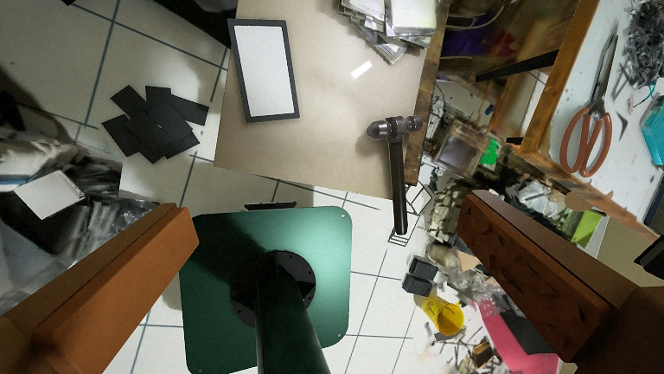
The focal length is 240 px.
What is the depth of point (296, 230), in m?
0.723
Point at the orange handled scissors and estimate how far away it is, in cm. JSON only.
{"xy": [594, 109], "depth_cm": 33.6}
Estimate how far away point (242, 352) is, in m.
0.725
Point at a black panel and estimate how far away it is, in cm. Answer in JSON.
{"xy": [155, 99], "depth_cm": 74.8}
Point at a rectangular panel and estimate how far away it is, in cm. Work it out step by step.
Pixel: (266, 70)
Edge pixels: (236, 72), (292, 64)
Size in pixels = √((292 − 236)² + (72 − 64)²) = 57 px
Real size ≈ 6.7 cm
Distance = focal length × real size / size in pixels = 240 × 6.7 / 57 = 28.2 cm
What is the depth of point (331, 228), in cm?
76.1
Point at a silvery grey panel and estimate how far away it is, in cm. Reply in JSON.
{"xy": [425, 39], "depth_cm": 33.2}
